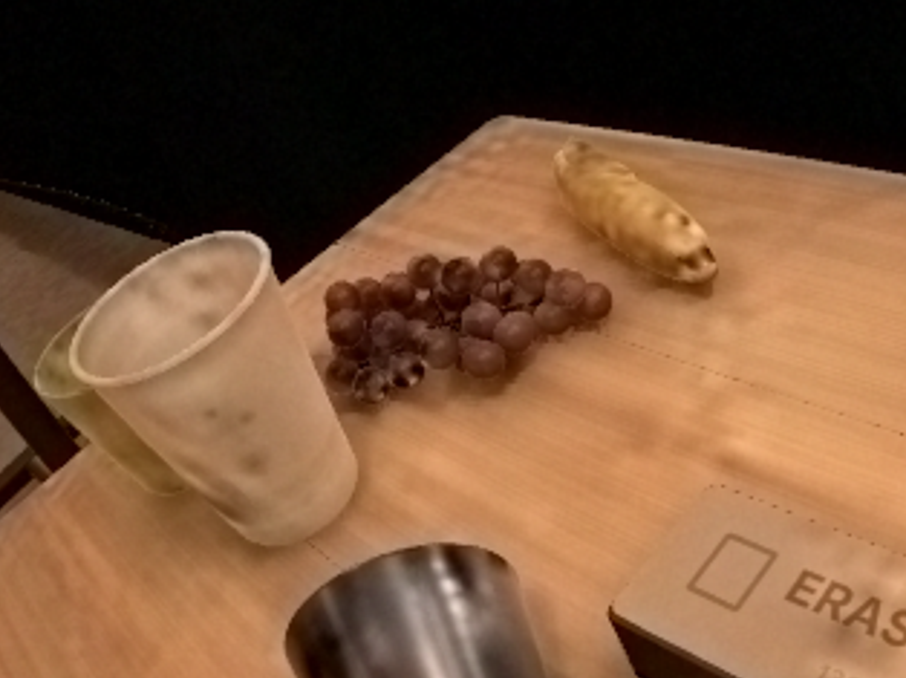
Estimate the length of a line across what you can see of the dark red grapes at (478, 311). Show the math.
Actual size ≈ 12.1 cm
Edges: (332, 344), (602, 284)
Size in pixels = √((602 - 332)² + (344 - 284)²) = 277 px
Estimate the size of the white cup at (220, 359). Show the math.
Actual size ≈ 12.7 cm
Edges: (129, 271), (354, 487)
Size in pixels = √((354 - 129)² + (487 - 271)²) = 312 px
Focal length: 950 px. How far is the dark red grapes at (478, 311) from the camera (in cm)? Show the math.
Depth = focal length · actual size / size in pixels = 950 · 12.1 / 277 = 41.5 cm
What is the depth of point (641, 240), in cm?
41.4
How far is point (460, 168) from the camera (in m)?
0.59
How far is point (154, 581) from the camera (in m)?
0.38
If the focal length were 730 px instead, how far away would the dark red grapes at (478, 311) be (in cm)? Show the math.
Depth = focal length · actual size / size in pixels = 730 · 12.1 / 277 = 31.9 cm
